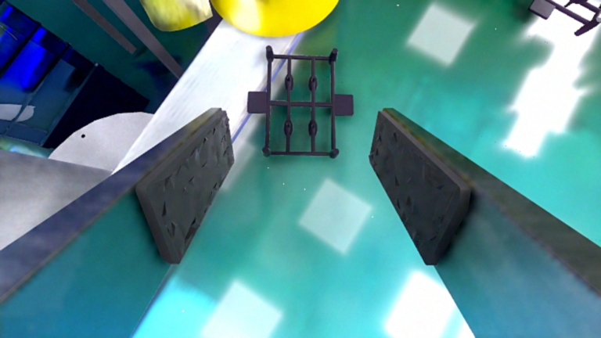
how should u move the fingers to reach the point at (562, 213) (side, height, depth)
149 millimetres to the right, 52 millimetres down and 13 millimetres forward.
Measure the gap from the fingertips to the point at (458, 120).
Something like 108 millimetres.
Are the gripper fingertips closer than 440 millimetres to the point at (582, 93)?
Yes.
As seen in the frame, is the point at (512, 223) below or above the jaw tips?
In the frame, the point at (512, 223) is below the jaw tips.
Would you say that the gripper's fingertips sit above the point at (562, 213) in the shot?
Yes.
